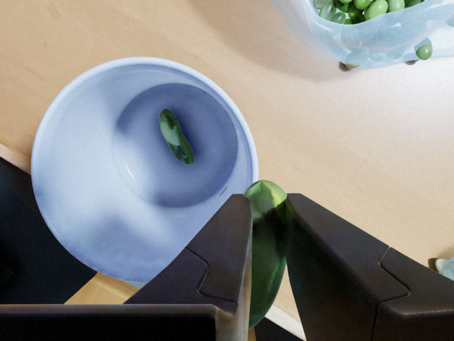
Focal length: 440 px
[request] hmm, the edamame pod at [167, 130]... left of my hand or right?
[reply] left
[request] In gripper-forward terms, how far away is the edamame pod at [167, 130] from the tips?
[reply] 16.1 cm
